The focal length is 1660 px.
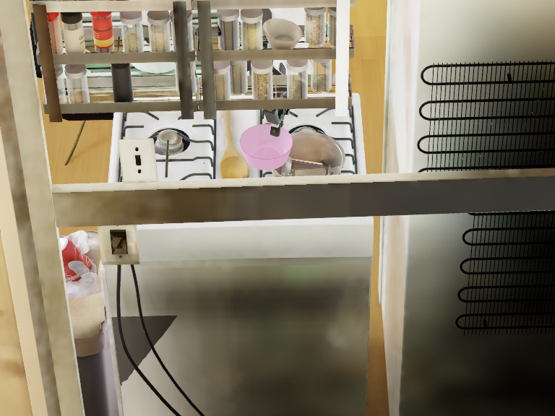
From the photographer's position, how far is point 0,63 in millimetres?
3162

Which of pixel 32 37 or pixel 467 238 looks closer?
pixel 467 238

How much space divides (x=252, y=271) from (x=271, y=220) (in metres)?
0.16

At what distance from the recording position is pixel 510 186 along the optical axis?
3476mm

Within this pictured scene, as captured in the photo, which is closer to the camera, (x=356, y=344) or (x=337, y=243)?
(x=337, y=243)

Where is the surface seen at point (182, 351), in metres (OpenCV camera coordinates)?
(-0.225, 0.340, 3.927)

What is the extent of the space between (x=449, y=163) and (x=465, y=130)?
0.12 meters

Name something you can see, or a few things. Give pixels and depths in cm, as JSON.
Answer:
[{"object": "pink bowl", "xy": [260, 139], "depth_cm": 375.8}, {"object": "glass jar", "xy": [75, 87], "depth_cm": 328.8}, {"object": "small white dish", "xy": [284, 37], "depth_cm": 328.6}, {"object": "stove grate", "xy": [214, 150], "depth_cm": 396.3}, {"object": "red capped spice shaker", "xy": [100, 42], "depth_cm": 323.7}]

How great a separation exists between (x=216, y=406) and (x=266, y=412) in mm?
126

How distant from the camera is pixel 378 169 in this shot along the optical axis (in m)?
5.30

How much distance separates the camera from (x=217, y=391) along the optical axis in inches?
158.69

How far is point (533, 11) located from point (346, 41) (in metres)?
0.37

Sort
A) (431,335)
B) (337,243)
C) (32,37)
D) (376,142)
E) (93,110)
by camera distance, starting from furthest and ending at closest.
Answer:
1. (376,142)
2. (32,37)
3. (431,335)
4. (337,243)
5. (93,110)

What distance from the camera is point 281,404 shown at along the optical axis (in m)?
4.07

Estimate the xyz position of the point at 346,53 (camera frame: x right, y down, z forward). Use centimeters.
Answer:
(13.5, -30.2, 323.8)

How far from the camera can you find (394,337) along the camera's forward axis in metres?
4.24

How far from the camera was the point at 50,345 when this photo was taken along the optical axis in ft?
12.38

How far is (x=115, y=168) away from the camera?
12.877 feet
